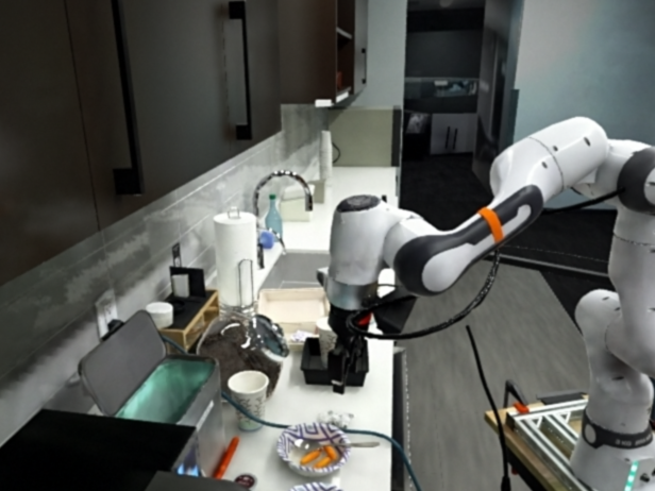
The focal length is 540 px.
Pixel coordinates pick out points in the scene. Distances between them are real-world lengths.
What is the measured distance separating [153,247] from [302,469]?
67.5 centimetres

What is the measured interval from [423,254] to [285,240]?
1756 mm

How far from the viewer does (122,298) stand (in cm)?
120.3

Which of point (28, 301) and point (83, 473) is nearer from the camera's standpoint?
point (83, 473)

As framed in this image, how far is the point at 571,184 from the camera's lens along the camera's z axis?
0.906 meters

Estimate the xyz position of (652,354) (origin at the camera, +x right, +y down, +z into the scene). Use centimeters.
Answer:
(56.4, 19.0, 96.9)

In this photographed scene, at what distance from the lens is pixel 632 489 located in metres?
1.114

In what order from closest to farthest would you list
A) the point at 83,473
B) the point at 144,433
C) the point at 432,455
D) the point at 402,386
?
the point at 83,473 → the point at 144,433 → the point at 402,386 → the point at 432,455

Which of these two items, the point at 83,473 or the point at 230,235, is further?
the point at 230,235

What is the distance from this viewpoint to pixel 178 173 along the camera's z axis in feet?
2.301

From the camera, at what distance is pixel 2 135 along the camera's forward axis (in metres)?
0.378

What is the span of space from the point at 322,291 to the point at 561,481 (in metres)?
0.859

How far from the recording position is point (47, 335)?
93.2 cm

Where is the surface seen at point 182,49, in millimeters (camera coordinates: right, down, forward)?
(-192, -258, 705)

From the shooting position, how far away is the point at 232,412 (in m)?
1.243

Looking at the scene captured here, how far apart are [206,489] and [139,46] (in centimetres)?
49.0

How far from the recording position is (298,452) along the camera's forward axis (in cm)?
111.4
